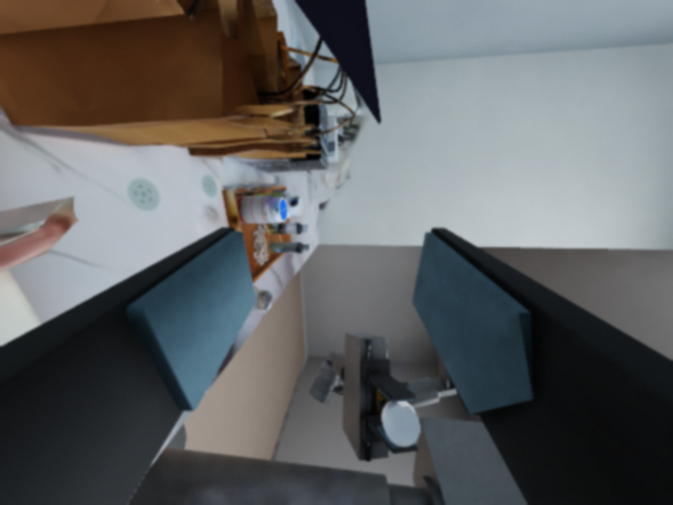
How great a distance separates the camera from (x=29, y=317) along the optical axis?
0.310ft

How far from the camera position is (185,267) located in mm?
45

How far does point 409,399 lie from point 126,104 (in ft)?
1.166

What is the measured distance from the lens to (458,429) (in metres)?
0.387

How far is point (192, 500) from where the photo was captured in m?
0.303

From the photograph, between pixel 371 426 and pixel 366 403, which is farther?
pixel 366 403

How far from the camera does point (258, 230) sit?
1.563 ft

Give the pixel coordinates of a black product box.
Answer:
(313, 159)

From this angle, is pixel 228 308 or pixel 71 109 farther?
pixel 71 109

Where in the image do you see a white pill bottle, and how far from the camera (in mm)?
(259, 205), 378 mm

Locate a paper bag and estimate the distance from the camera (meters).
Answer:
(193, 151), 0.293 meters

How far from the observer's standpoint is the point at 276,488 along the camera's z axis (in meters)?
0.315

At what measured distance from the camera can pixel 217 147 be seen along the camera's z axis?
0.286 meters

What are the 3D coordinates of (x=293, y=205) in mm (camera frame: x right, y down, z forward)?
(-91, -100, 440)

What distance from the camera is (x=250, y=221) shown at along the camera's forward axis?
39.8 centimetres

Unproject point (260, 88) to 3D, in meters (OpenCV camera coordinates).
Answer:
(-0.070, -0.152, 0.192)

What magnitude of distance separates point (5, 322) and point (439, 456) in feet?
1.681

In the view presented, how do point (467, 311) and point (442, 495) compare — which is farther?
point (442, 495)

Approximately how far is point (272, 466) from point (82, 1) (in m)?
0.548

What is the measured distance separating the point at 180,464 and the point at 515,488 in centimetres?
53.1
